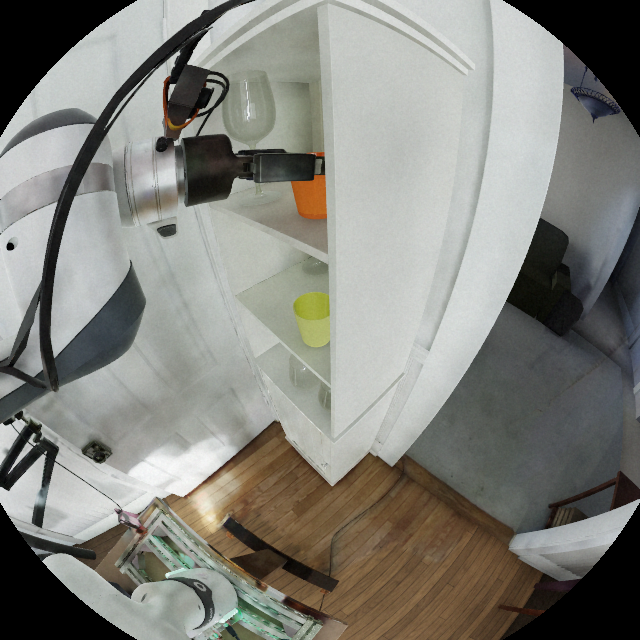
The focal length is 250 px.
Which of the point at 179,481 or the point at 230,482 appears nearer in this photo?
the point at 179,481

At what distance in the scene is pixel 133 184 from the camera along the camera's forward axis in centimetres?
15.0

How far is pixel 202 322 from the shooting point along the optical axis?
0.778 metres

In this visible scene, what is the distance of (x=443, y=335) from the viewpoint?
0.562m

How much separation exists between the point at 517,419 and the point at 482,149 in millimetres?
1812

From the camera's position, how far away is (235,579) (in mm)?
332

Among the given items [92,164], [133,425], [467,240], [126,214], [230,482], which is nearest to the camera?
[92,164]

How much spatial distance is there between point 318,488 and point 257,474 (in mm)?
349

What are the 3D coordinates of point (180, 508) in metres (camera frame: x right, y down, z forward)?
(-0.794, 1.073, 1.009)

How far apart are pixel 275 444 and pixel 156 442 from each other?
2.384 feet

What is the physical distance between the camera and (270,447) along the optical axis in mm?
1341

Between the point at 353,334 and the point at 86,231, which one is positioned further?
the point at 353,334

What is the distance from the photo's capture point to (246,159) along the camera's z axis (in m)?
0.203

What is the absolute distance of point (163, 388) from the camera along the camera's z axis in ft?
2.452

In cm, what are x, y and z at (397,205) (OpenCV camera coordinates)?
(9.1, -13.4, 26.8)

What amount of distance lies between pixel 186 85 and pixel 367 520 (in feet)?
5.114

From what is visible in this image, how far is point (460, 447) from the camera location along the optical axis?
1259mm
